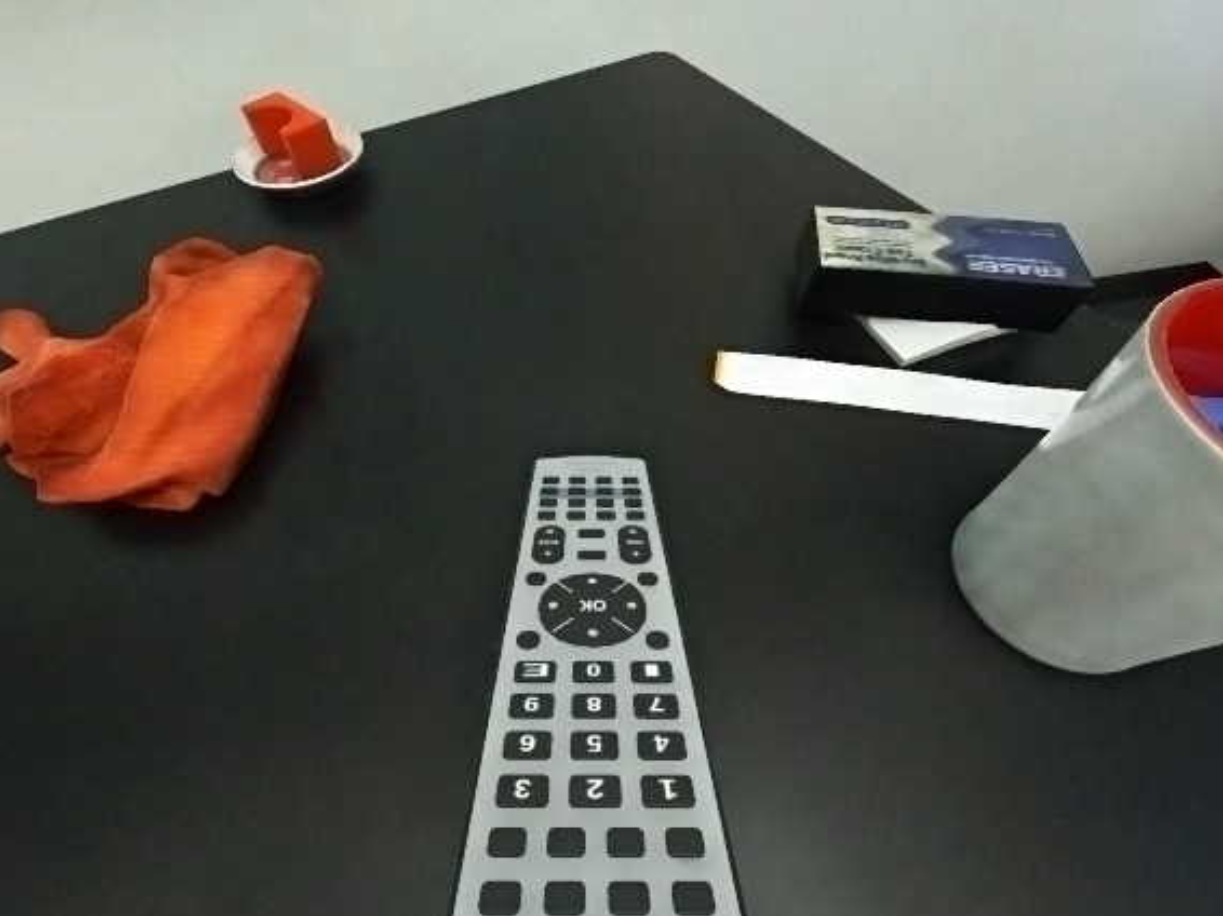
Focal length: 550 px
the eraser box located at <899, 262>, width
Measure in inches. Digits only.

2.2

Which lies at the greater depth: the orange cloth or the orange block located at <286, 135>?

orange block

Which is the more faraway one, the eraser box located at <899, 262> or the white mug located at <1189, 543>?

eraser box

